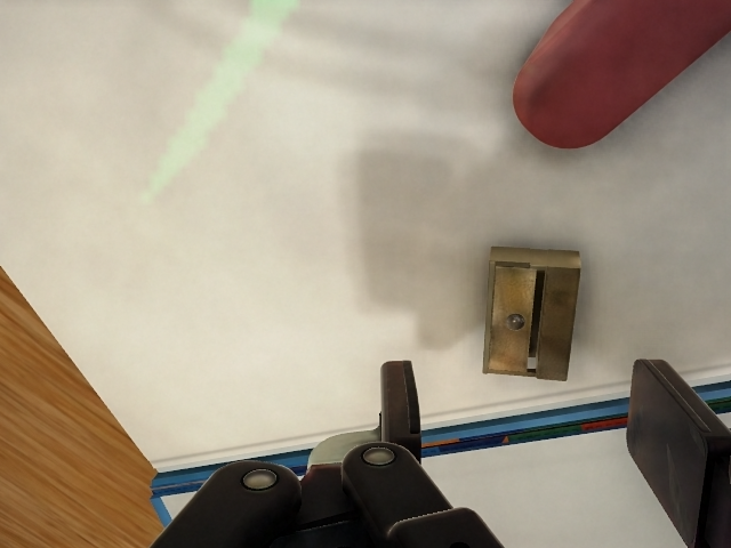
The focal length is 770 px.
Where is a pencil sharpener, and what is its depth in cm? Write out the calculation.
Pixel: (512, 330)
Edge pixels: (486, 310), (575, 316)
Size in pixels = √((575 − 486)² + (316 − 310)²) = 89 px
True size ≈ 2.0 cm
Distance from the camera = focal length × true size ÷ size in pixels = 770 × 2.0 ÷ 89 = 17.3 cm
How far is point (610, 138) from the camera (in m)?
0.15
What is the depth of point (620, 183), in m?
0.16
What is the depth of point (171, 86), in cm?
16.5
